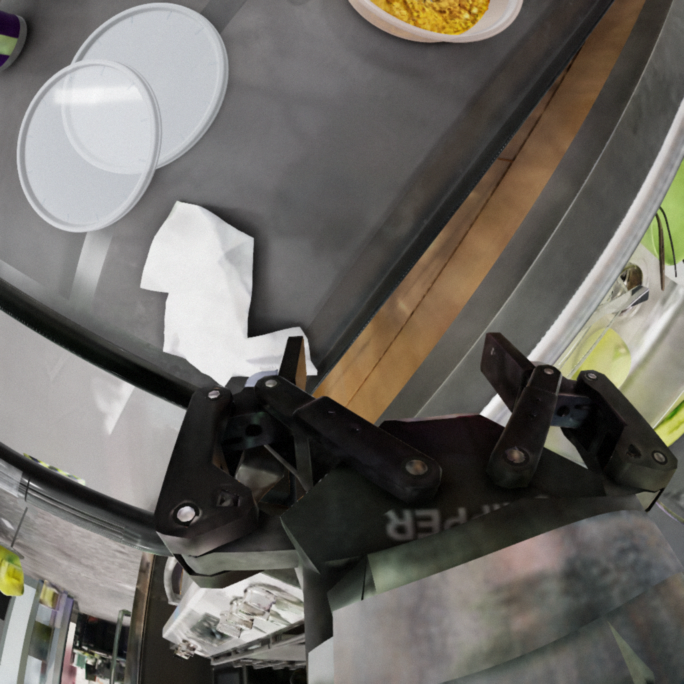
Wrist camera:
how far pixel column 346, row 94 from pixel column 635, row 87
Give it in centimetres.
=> 22.4
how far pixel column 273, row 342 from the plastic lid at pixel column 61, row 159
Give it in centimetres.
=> 20.4
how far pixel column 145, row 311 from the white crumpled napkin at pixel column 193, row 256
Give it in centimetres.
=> 8.0
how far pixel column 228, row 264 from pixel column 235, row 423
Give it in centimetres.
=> 12.3
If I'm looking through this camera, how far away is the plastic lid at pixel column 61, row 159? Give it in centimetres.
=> 15.2
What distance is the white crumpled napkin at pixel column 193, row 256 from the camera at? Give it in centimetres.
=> 18.8
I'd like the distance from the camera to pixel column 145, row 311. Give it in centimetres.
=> 23.2
